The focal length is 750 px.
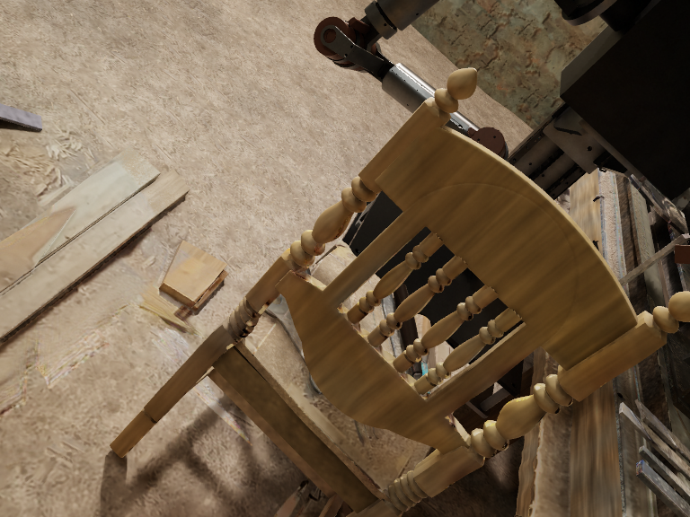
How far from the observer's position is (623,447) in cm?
117.8

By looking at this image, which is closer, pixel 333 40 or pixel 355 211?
pixel 355 211

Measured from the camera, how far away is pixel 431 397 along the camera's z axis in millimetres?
1008

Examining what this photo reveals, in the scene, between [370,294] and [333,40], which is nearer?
[370,294]

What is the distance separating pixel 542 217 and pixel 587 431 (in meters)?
0.573

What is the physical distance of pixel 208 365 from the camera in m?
1.144

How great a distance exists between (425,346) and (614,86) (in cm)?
63.0

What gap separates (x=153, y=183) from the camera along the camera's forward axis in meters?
1.821

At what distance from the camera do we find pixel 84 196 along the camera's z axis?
1635mm

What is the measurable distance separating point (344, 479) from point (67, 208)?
0.861m

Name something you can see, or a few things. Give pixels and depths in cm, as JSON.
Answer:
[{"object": "light brown wood block", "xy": [192, 262], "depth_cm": 172.6}, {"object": "flat metal bar", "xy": [676, 461], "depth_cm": 109.2}]

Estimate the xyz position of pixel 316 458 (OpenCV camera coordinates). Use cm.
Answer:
(-4.3, 30.4, 113.5)

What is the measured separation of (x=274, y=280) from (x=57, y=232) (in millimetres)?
683

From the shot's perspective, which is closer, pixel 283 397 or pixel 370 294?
pixel 370 294

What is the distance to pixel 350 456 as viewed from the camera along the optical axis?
110.5 centimetres

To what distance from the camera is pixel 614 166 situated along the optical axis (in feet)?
4.796

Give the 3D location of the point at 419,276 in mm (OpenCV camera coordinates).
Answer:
(157, 37, 1587)

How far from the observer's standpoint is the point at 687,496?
1044mm
